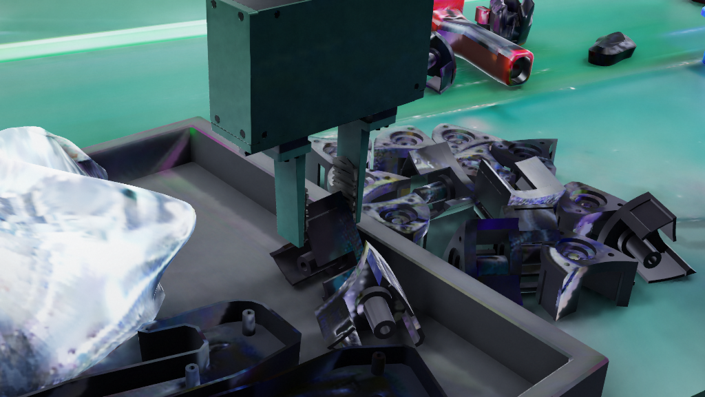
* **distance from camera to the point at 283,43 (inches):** 20.2
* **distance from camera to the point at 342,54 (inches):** 21.6
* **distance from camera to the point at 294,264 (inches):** 26.0
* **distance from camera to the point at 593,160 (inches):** 34.9
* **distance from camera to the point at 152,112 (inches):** 37.0
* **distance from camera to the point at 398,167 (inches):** 32.4
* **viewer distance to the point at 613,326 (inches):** 25.5
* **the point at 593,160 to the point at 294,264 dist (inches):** 14.7
